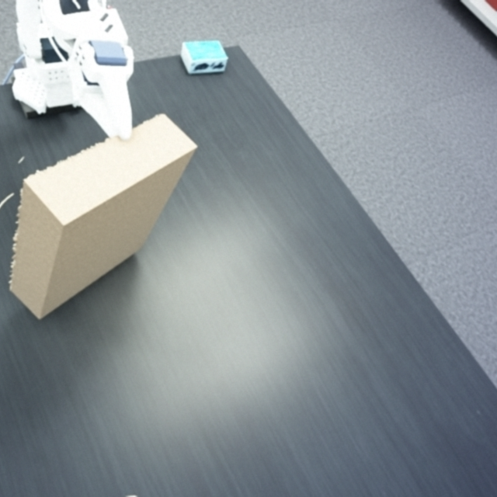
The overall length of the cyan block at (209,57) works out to 0.081 m.
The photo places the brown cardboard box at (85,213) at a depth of 0.408 m.
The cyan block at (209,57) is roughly 0.056 m across.
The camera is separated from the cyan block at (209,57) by 0.885 m.
